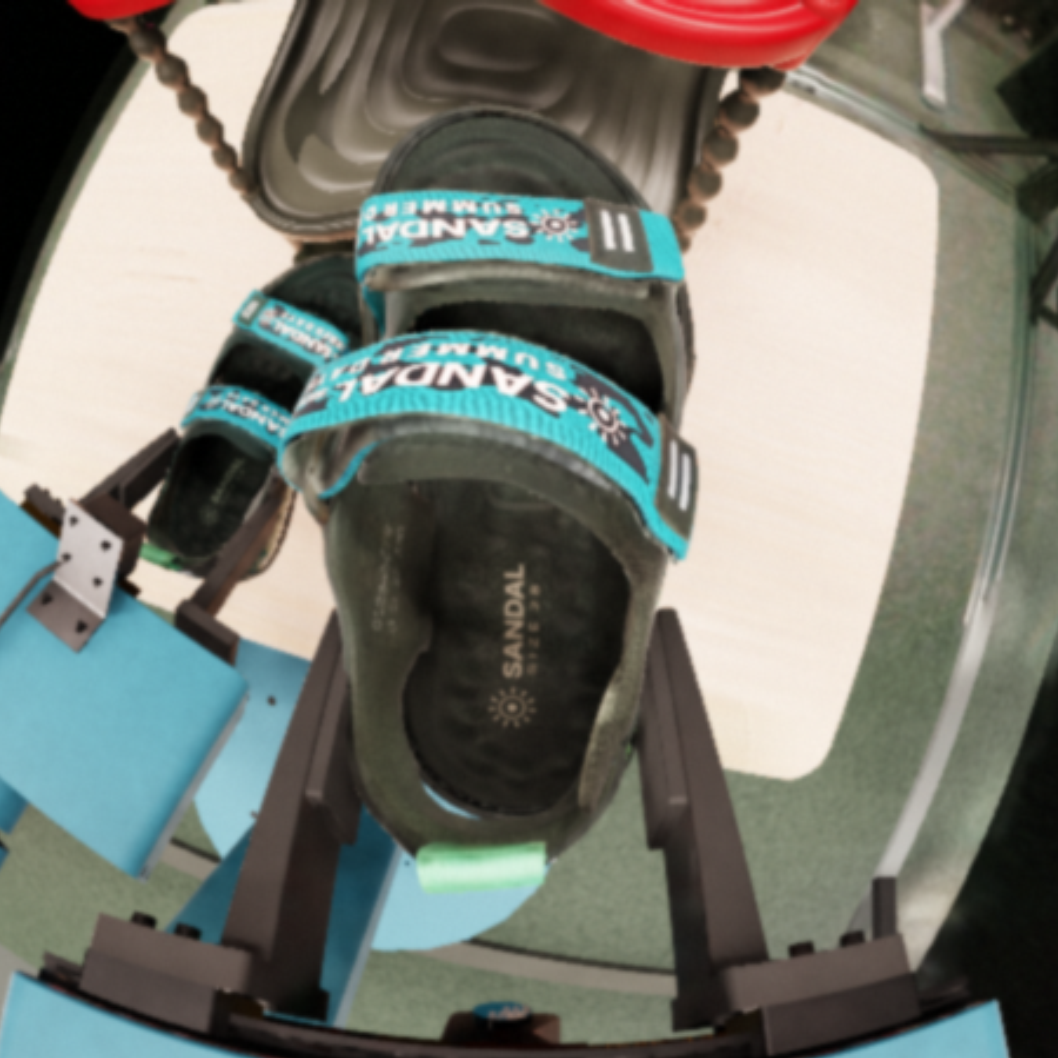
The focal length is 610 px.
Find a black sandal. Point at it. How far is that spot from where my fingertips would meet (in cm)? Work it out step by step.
Where the fingertips would meet: pixel (503, 648), depth ≈ 12.5 cm
Black sandal: pixel (471, 377), depth ≈ 8.0 cm
Forward = object depth − fingertip depth = 8.0 − 12.5 = -4.5 cm
Right of the fingertips ≈ -0.2 cm
Down from the fingertips ≈ -4.3 cm
Distance = √(forward² + right² + down²) = √((-4.5)² + (-0.2)² + (-4.3)²) = 6.2 cm
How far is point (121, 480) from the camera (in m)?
0.22
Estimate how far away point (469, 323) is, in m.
0.14
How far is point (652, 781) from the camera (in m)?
0.10
